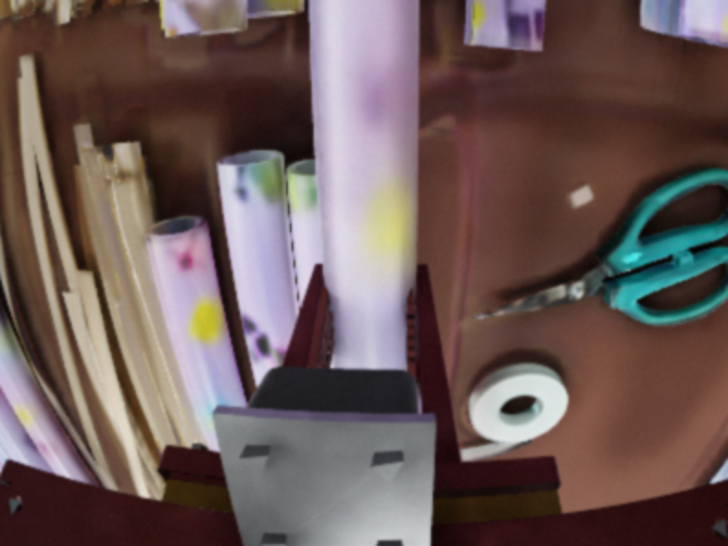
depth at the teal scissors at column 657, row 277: 197 mm.
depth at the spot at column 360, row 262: 128 mm.
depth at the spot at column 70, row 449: 294 mm.
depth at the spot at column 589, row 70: 165 mm.
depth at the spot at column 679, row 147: 181 mm.
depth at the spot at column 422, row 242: 208 mm.
